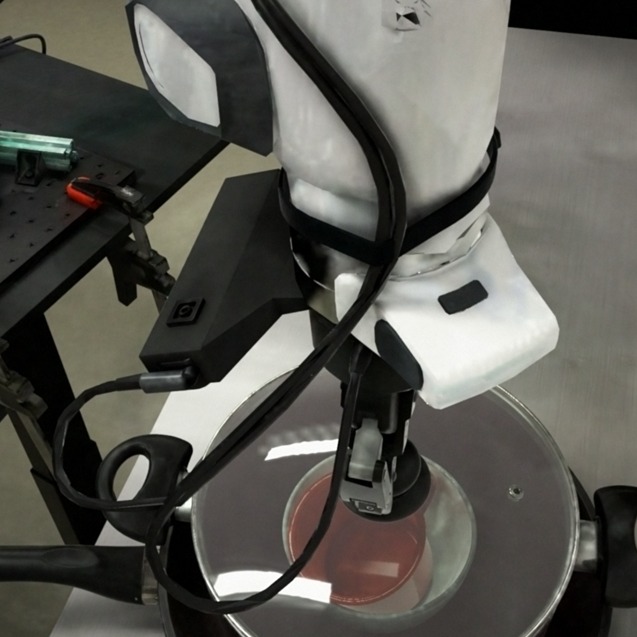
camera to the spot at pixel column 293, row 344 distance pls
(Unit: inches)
~32.9 in
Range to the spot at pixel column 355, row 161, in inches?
~13.1 in
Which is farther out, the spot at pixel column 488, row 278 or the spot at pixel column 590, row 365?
the spot at pixel column 590, row 365
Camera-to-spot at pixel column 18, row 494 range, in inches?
~71.3 in
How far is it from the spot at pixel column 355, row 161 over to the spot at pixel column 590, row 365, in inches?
~21.1 in
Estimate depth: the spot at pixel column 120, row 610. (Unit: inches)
~26.1 in
